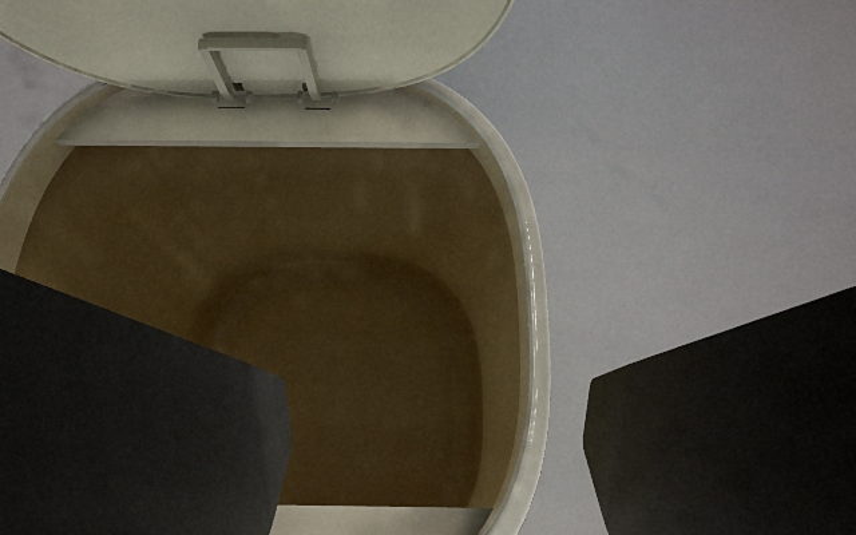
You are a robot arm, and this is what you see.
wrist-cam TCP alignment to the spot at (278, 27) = 3 centimeters to the left and 4 centimeters up.
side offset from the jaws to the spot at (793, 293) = 16 centimeters to the right.
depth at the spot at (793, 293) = 30 centimeters.
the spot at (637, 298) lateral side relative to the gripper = Right.
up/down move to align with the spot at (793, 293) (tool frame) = 9 centimeters down.
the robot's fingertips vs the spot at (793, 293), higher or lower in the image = Lower.
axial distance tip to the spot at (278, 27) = 9 centimeters.
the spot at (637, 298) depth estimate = 30 centimeters.
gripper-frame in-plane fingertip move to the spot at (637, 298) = 9 centimeters to the right and 9 centimeters down.
